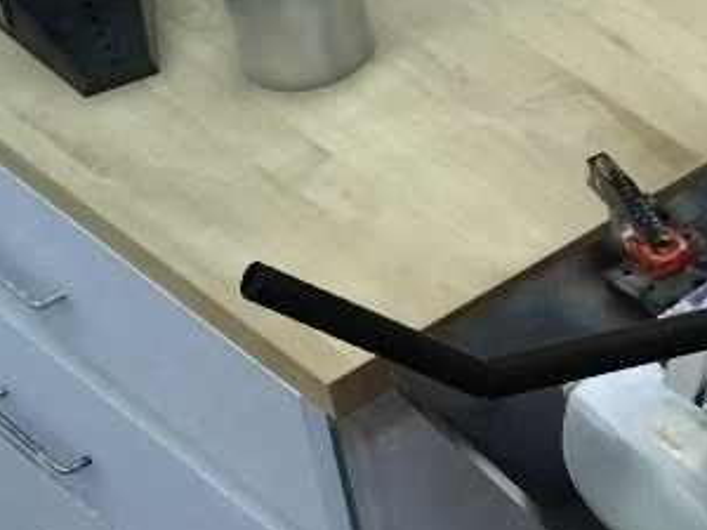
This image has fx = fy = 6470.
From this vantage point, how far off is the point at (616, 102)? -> 447 cm
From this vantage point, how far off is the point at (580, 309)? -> 425 cm
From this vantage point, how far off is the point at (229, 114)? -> 454 cm
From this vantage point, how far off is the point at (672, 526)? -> 398 cm
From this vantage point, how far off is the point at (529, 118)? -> 448 cm
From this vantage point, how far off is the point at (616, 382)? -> 403 cm
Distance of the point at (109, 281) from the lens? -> 454 cm
